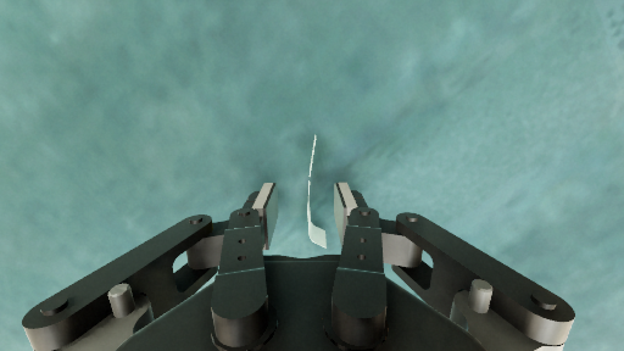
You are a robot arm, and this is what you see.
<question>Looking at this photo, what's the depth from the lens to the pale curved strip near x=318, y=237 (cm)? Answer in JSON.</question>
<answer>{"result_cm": 16.5}</answer>
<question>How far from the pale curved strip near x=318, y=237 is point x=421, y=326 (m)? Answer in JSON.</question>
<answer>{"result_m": 0.105}</answer>
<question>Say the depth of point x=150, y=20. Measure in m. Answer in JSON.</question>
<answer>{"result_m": 0.136}</answer>
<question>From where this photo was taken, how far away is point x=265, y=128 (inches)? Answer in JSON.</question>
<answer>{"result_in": 6.1}</answer>
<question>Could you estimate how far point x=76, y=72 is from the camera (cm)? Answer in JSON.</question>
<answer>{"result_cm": 14.5}</answer>
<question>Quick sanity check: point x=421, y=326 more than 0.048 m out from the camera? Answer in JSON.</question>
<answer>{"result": true}</answer>
